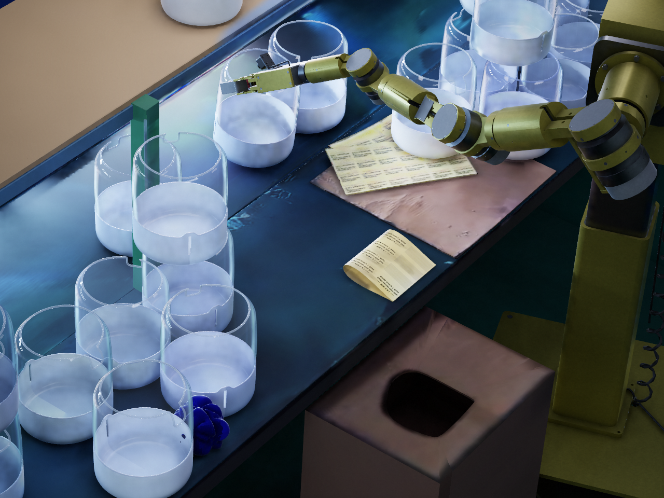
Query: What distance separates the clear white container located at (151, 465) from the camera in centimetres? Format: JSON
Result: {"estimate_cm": 351}
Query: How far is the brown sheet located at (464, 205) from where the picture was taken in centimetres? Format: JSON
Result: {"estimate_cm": 429}
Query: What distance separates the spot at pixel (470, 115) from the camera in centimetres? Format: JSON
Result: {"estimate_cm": 379}
